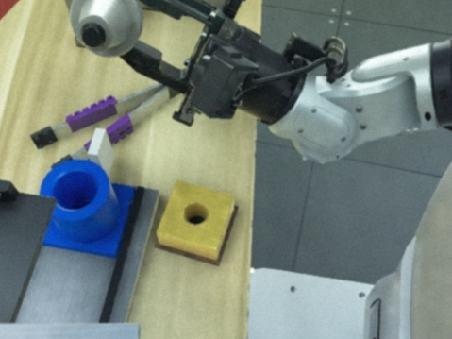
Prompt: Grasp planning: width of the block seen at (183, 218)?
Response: 0.056 m

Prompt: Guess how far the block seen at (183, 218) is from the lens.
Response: 0.371 m

